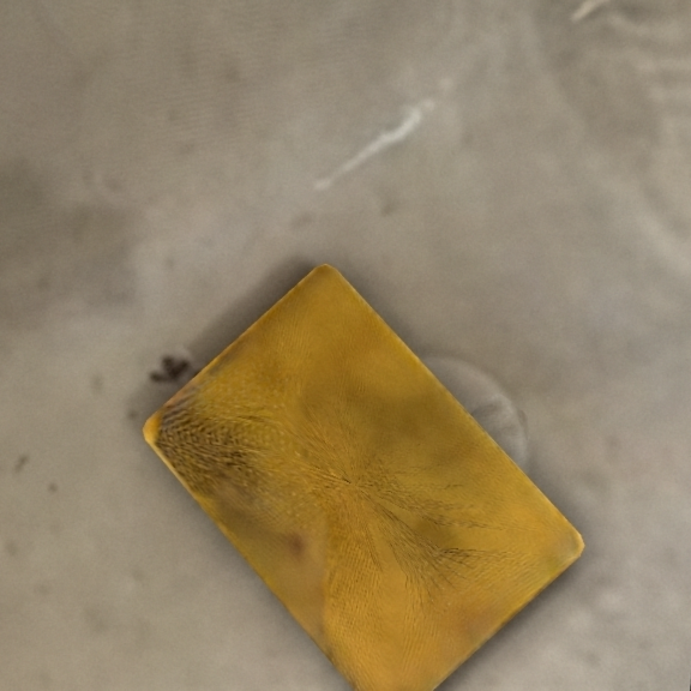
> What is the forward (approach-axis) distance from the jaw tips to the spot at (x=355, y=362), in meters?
About 0.170 meters.
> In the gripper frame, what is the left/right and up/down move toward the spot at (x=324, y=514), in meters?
The in-plane displacement from the gripper axis to the spot at (x=324, y=514) amounts to 0.002 meters to the left and 0.058 meters down.
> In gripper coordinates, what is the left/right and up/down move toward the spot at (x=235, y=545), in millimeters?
Go 26 millimeters to the left and 67 millimeters down.
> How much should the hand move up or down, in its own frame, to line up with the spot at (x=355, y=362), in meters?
For the arm to point straight at the spot at (x=355, y=362), its up/down shift in the end effector's frame is 0.019 meters down.
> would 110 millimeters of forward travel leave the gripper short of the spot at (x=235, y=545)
Yep
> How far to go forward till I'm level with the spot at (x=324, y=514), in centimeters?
15.7 centimeters ahead.
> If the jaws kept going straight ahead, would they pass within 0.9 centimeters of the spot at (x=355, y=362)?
Nope
